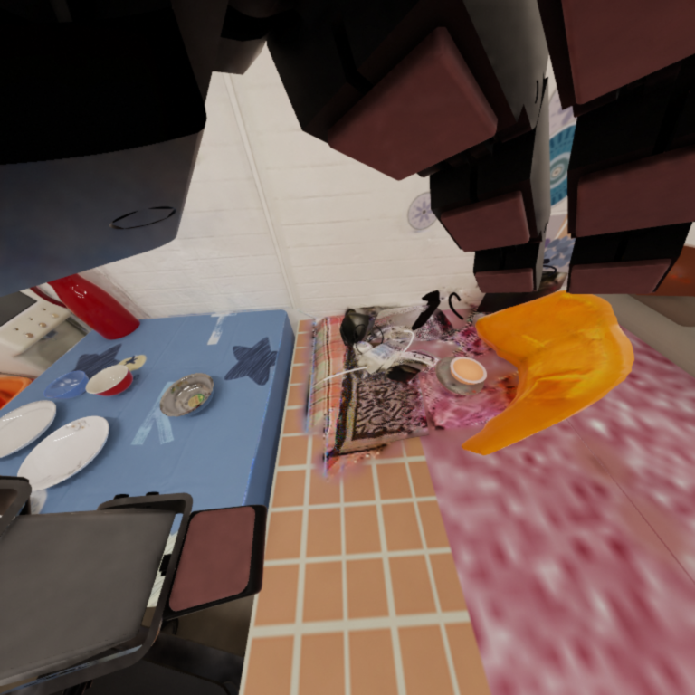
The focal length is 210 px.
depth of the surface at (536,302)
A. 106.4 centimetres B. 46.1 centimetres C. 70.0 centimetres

C

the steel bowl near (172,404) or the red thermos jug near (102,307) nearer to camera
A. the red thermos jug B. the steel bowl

B

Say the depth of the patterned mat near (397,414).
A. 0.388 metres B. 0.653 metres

B

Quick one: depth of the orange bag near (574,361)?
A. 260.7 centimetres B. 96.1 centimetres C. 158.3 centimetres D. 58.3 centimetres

D

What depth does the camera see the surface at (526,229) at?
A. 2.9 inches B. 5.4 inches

A

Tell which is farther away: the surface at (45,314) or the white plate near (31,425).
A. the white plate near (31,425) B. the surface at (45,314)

B

